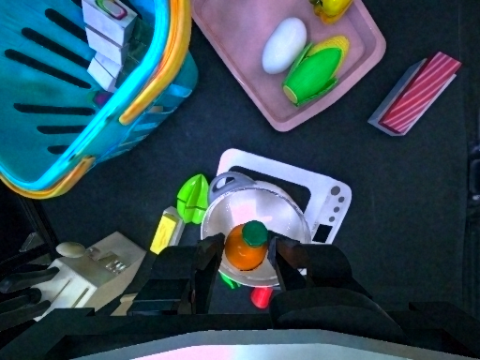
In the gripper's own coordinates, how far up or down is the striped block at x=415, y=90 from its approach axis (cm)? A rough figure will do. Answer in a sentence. Move the gripper 15 centimeters up.
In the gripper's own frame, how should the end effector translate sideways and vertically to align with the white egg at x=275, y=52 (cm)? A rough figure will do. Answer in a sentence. Go 3 centimeters right and 19 centimeters up.
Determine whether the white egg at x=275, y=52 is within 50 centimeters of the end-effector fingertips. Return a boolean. true
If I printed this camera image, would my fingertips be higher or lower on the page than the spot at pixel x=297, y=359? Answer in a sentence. The fingertips are higher in the camera image.
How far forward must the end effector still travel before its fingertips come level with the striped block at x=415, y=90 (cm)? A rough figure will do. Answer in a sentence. The striped block at x=415, y=90 is 2 centimeters ahead.
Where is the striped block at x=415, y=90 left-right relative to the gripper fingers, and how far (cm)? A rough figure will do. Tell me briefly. Something like 18 centimeters right.
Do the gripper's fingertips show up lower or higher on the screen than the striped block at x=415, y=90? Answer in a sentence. In the 2D image, the gripper's fingertips appear lower than the striped block at x=415, y=90.
